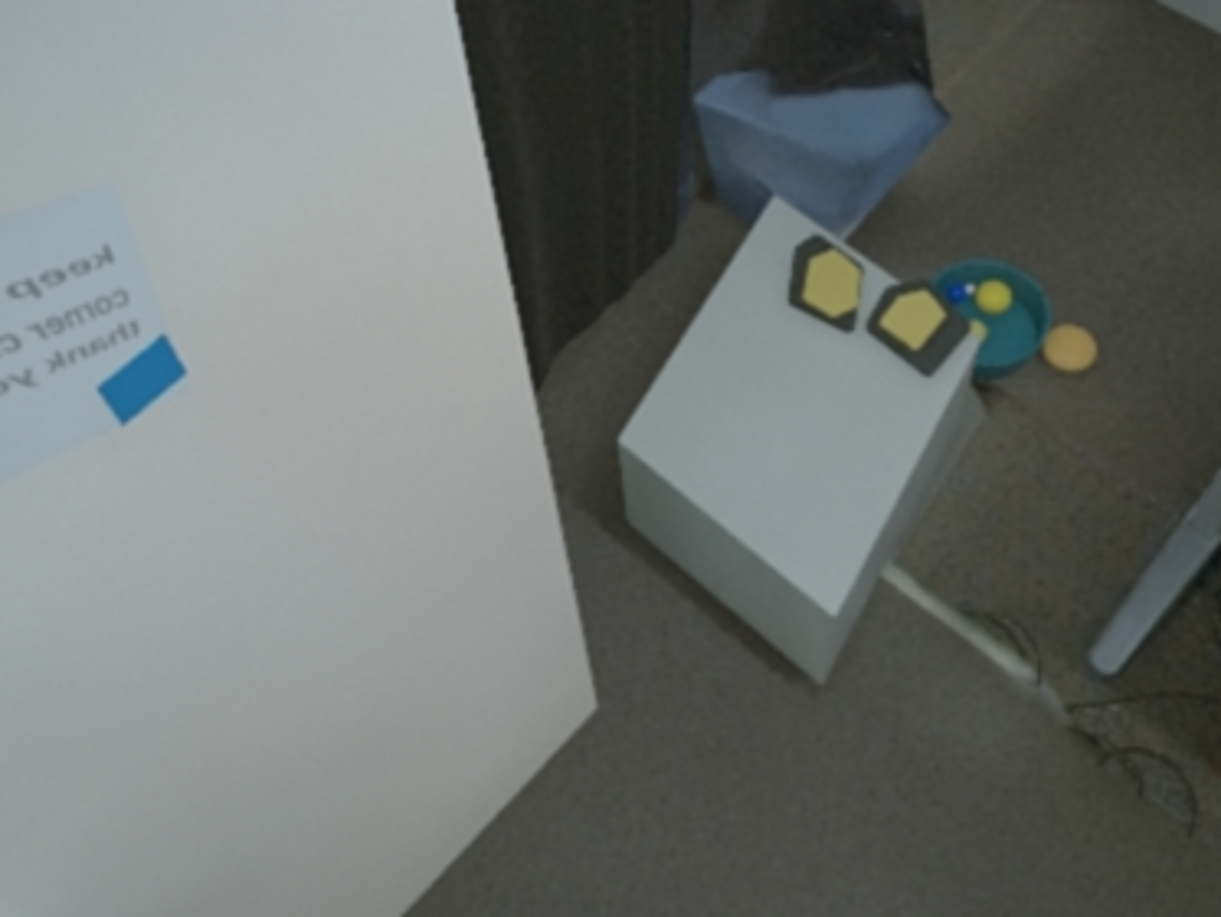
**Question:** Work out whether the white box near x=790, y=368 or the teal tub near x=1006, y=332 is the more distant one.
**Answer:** The teal tub.

